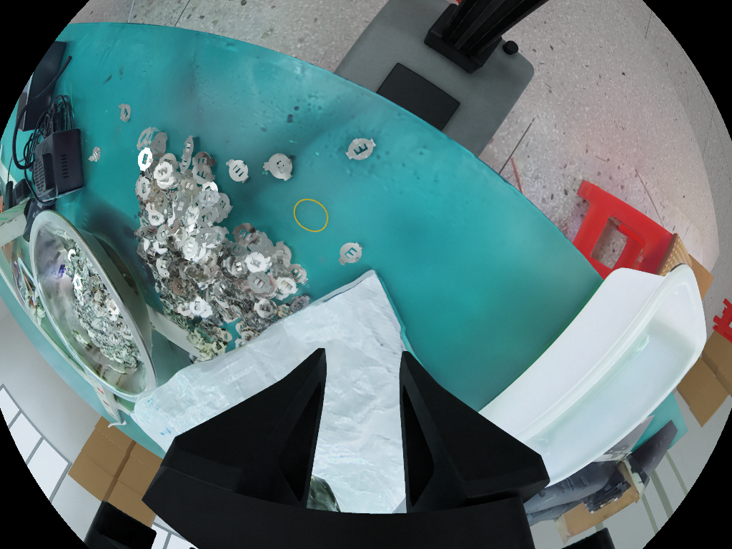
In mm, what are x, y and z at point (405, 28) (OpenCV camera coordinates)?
(105, -651, 492)

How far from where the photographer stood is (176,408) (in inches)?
6.53

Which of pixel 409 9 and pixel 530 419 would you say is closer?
pixel 530 419

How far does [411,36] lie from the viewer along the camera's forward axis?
50.4 centimetres

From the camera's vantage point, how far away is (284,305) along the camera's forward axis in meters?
0.231

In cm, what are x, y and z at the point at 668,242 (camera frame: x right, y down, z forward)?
(93.8, -9.9, 44.4)

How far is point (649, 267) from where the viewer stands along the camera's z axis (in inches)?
20.01

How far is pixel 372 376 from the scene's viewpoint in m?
0.202

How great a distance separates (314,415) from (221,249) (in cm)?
17.8

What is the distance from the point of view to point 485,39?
348 mm

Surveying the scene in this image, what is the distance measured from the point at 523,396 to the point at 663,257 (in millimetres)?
798

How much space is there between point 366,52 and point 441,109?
0.253 m

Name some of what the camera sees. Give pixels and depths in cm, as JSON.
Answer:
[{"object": "flat silver disc", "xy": [350, 156], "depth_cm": 17.8}, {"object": "white plastic bin", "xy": [621, 322], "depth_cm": 16.2}, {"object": "black box", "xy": [76, 179], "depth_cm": 17.0}]

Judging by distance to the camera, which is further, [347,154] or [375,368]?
[375,368]

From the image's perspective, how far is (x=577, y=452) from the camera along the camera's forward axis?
0.284 metres

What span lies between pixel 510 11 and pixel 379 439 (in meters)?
0.593

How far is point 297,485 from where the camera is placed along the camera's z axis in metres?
0.072

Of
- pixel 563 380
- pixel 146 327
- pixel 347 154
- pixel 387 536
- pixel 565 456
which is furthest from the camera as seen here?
pixel 565 456
